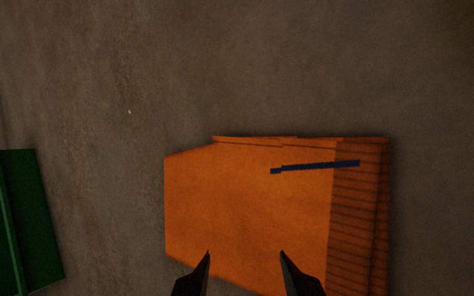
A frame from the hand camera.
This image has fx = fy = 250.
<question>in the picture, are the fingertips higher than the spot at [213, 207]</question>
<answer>No.</answer>
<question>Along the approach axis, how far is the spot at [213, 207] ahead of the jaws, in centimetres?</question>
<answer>About 11.5 centimetres.</answer>
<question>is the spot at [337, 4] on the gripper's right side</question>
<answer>Yes.</answer>
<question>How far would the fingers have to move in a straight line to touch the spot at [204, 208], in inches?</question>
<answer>About 5.1 inches.</answer>
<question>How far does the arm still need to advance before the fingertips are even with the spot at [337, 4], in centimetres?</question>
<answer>About 8.7 centimetres.</answer>
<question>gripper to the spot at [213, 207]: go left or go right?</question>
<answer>Left.</answer>
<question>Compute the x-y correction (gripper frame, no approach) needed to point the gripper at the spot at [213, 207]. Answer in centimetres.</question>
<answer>2.9 centimetres left, 2.1 centimetres down.</answer>
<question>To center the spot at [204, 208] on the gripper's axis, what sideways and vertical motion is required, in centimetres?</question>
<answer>4.0 centimetres left, 2.6 centimetres down.</answer>
